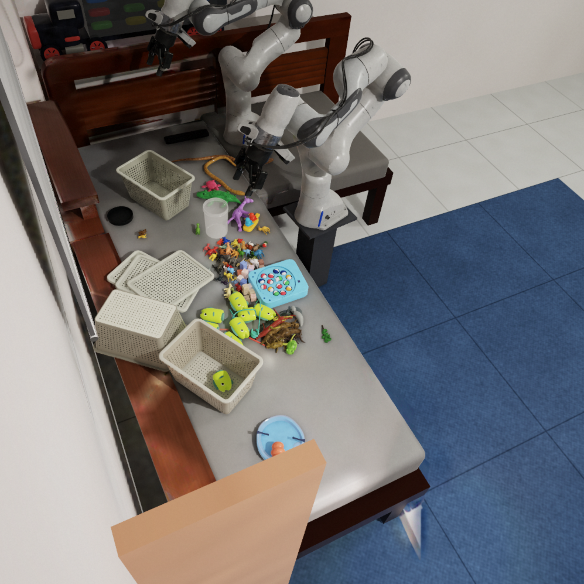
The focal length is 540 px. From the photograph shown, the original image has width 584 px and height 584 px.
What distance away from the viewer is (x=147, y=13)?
1.979m

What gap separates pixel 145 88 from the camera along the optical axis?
2.360 m

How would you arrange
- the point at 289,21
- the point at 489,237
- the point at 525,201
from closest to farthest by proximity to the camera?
1. the point at 289,21
2. the point at 489,237
3. the point at 525,201

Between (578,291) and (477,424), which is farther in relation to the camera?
(578,291)

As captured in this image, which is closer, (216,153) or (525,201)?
(216,153)

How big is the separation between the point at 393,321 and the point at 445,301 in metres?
0.287

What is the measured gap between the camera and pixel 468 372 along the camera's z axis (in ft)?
7.527

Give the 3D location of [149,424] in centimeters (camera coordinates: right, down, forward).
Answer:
(-41.2, 38.4, 156.5)

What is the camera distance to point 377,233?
109.60 inches

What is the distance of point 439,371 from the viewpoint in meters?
2.290

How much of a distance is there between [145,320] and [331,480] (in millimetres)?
713

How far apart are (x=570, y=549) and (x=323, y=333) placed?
113.5 cm

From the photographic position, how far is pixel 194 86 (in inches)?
96.74

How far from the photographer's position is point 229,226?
2131 mm

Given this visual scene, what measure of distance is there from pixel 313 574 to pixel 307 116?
1449mm

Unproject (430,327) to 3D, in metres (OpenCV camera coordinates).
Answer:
(0.619, 0.160, 2.429)

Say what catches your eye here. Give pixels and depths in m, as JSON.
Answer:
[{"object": "open beige basket", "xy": [197, 338], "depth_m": 1.717}, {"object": "basket lid", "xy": [159, 265], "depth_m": 1.928}, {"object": "clear plastic jar", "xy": [217, 229], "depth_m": 2.042}, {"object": "black jar lid", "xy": [123, 219], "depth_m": 2.113}, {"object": "plastic basket", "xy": [144, 195], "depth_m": 2.086}]

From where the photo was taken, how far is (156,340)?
1.590 m
